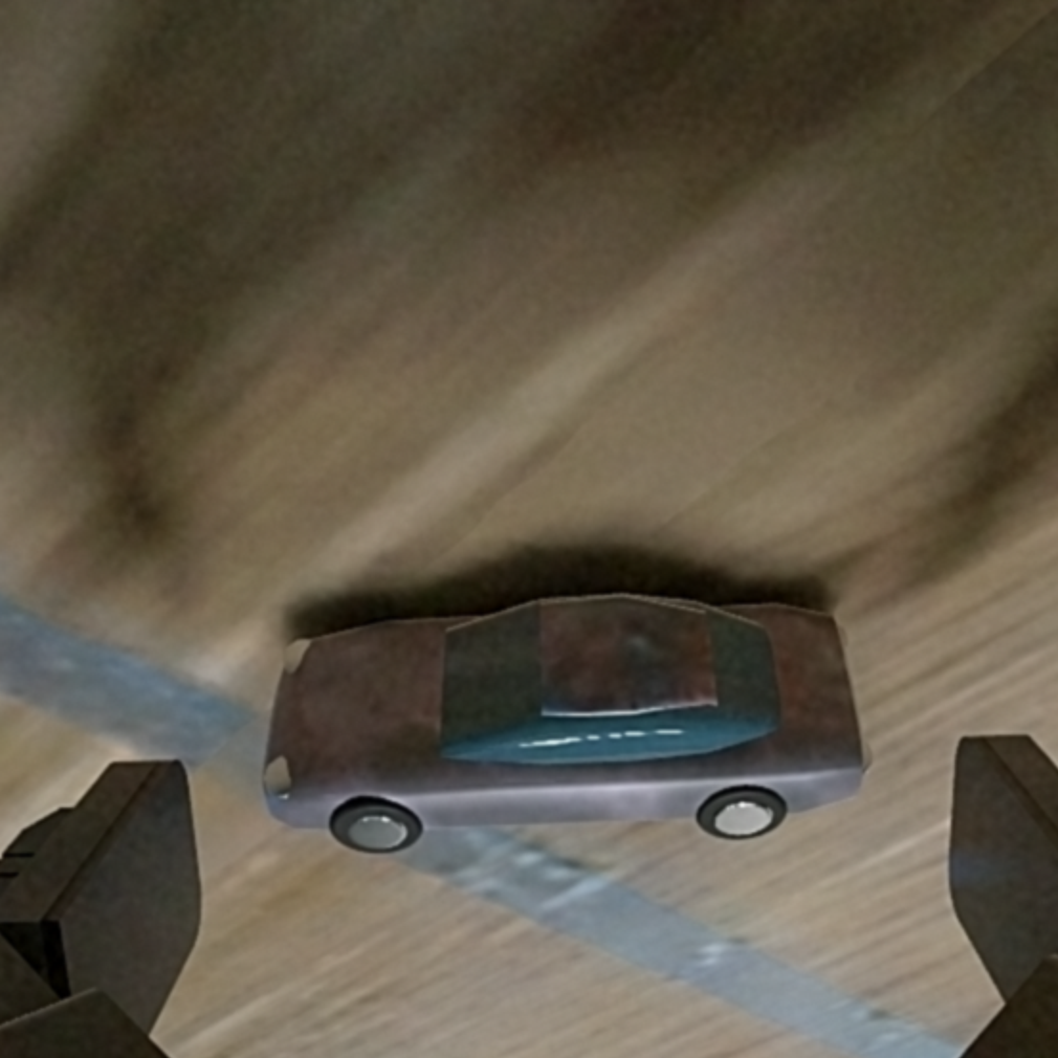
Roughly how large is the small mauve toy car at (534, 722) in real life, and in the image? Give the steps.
True span ≈ 7.1 cm
Endpoints: (268, 732), (858, 710)
Apparent span = √((858 - 268)² + (732 - 710)²) = 590 px
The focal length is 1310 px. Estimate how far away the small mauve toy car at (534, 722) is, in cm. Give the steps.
Depth = focal length · true span / apparent span = 1310 · 7.1 / 590 = 15.8 cm
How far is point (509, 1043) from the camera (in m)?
0.274
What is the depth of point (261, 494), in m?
0.153
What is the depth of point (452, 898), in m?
0.226
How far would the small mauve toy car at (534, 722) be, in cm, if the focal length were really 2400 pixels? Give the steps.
Depth = focal length · true span / apparent span = 2400 · 7.1 / 590 = 28.9 cm
